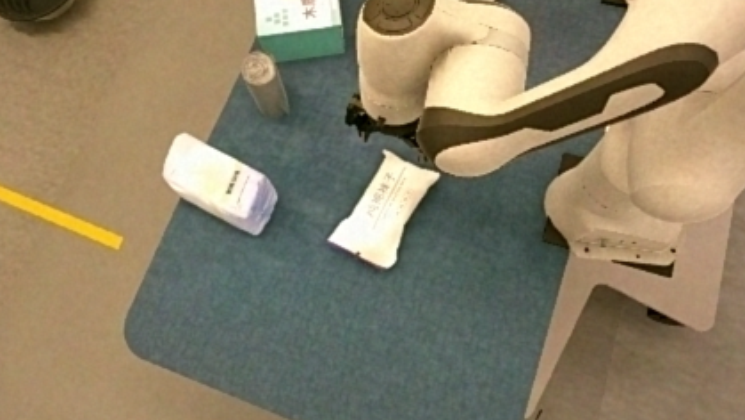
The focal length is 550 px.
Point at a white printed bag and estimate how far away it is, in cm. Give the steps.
Position in the image: (381, 230)
Endpoints: (356, 259), (407, 162)
Apparent size = √((407 - 356)² + (259 - 162)²) = 110 px
Real size ≈ 20.0 cm
Depth = focal length · real size / apparent size = 550 · 20.0 / 110 = 100.0 cm
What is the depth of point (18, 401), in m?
1.760
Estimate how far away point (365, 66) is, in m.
0.594
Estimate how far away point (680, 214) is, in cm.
59.8
